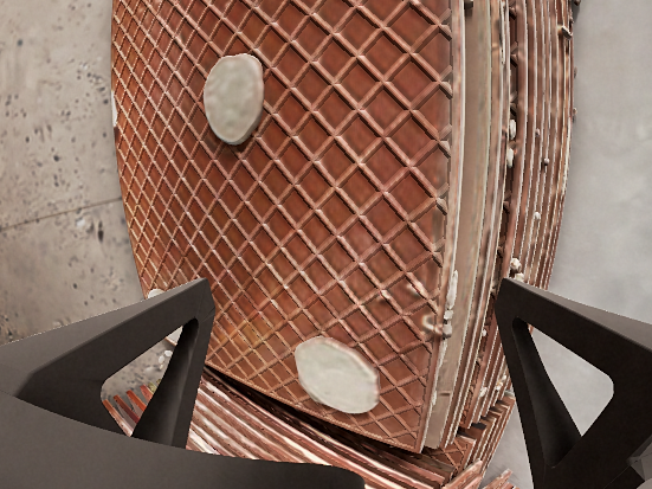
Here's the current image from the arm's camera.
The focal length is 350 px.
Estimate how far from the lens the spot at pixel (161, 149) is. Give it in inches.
7.9 inches
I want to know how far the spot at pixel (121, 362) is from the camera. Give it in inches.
2.5 inches
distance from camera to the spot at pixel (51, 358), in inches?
1.8 inches
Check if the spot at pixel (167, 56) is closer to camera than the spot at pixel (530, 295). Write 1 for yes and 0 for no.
0
